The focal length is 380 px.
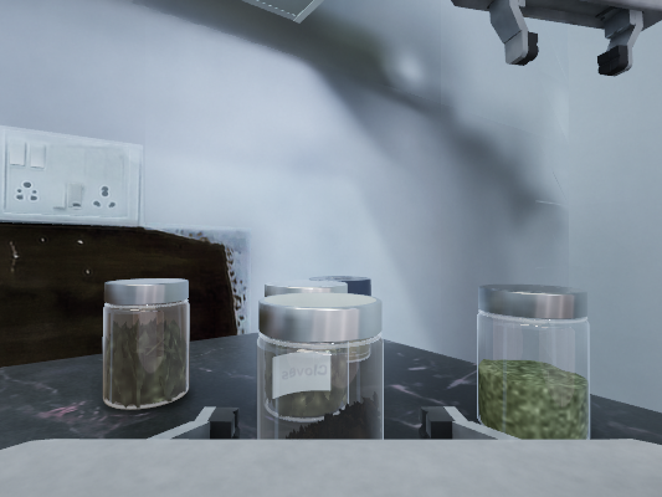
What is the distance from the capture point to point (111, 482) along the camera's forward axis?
9.0 centimetres

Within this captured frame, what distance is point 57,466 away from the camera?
96 mm

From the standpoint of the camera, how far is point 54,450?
0.341 ft

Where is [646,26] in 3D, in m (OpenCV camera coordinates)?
(0.272, -0.191, 0.345)

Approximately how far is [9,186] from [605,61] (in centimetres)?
78.2

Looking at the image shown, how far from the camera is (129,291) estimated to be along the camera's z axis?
34.3cm

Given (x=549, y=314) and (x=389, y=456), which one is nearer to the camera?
(x=389, y=456)

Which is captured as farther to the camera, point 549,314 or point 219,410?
point 549,314

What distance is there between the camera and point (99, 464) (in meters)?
0.10

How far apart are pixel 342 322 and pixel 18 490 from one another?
5.76 inches

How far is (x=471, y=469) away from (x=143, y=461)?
8.6 cm

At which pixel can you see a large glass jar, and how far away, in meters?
[136,364], 0.342 meters

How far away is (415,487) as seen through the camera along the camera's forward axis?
0.09m

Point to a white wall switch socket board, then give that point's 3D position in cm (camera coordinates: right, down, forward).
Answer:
(90,170), at (-42.1, -13.5, 65.1)

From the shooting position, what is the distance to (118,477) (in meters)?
0.09

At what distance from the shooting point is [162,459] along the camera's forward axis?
101 millimetres

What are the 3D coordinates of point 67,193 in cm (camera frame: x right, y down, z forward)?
(-44.8, -9.3, 63.1)
